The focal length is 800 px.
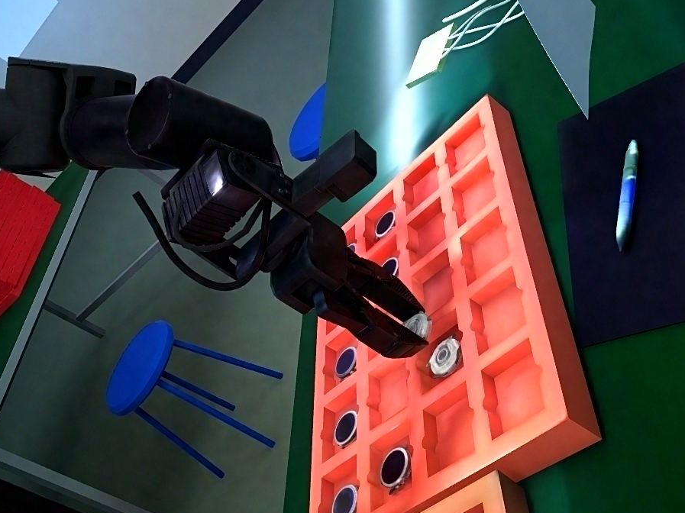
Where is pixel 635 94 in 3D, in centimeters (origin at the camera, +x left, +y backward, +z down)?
(-31.5, -85.4, -17.4)

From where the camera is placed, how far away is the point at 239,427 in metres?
2.469

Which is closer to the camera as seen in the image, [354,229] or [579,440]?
[579,440]

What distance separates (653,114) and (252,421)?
82.79 inches

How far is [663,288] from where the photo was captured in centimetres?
68.8

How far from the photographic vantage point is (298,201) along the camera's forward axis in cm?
68.1

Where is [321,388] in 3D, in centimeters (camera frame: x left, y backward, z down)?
(2.5, -97.6, 16.1)

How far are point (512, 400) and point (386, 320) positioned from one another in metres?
0.138

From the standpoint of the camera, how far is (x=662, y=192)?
0.749 meters

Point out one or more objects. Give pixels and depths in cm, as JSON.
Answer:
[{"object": "hanging paper sheet", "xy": [560, 6], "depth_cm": 65.3}, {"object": "pale rectangular block", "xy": [424, 63], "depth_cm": 128.6}]

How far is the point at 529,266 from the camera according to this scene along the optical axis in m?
0.772

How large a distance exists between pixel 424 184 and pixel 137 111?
0.446 m

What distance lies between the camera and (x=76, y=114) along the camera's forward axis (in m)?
0.851

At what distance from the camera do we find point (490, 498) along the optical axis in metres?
0.665

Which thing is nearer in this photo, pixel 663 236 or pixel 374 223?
pixel 663 236

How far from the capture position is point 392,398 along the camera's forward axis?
881mm

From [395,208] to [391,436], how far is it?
0.340 meters

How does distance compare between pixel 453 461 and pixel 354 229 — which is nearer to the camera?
pixel 453 461
